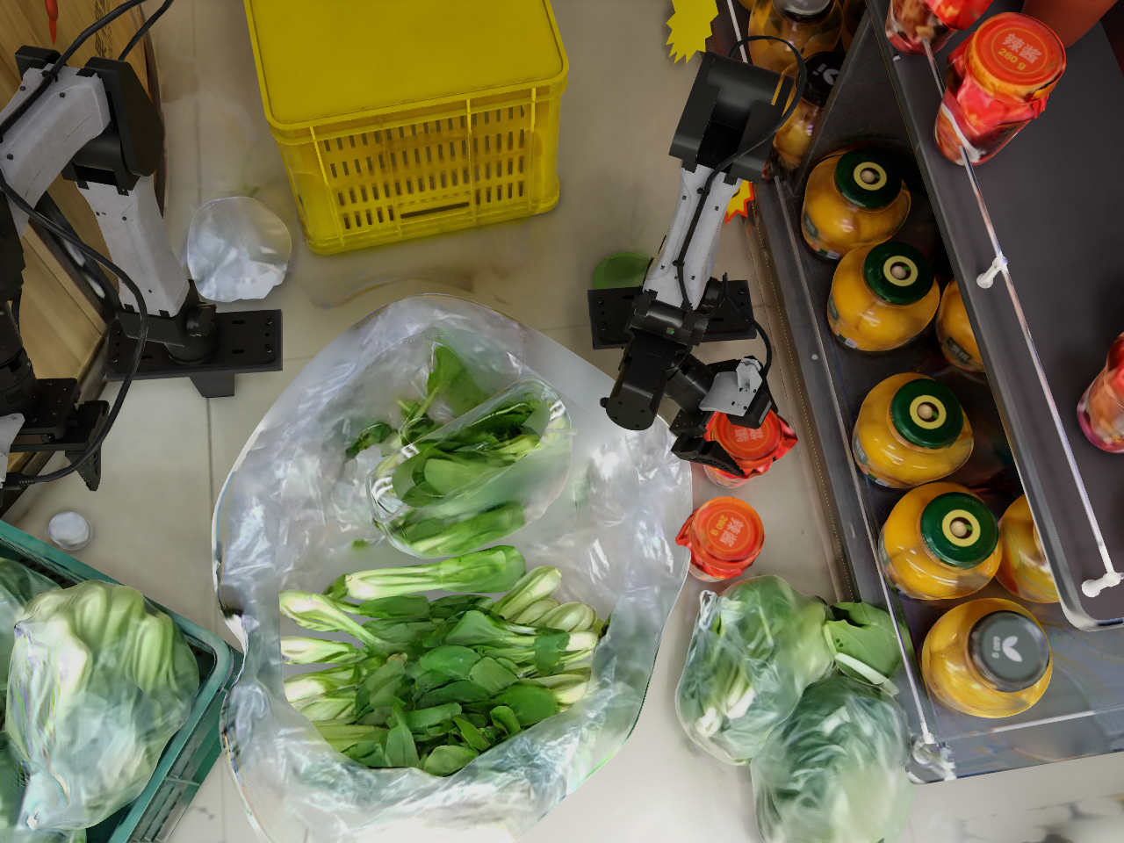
Does the relish jar at (970,112) fit in 0.06 m of space side to side? Yes or no? no
What's the length of the vector from the yellow plastic crate at (493,68) to the relish jar at (970,112)? [m] Roughly is fine. Just the number. 0.6
Depth estimate for the clear plastic bag at (488,512), please. [m] Roughly is fine. Just the number. 1.3
Width of the peach jar at (963,550) greater than 0.2 m? Yes or no? no
Of the relish jar at (970,112) and the plastic bag at (260,243), which is a longer way from the camera? plastic bag
How far is it from the plastic bag at (260,243) over to the peach jar at (963,550)? [m] Roughly is fine. Just the number. 1.0
narrower than 0.3 m, the plastic bag at (260,243)? Yes or no? yes
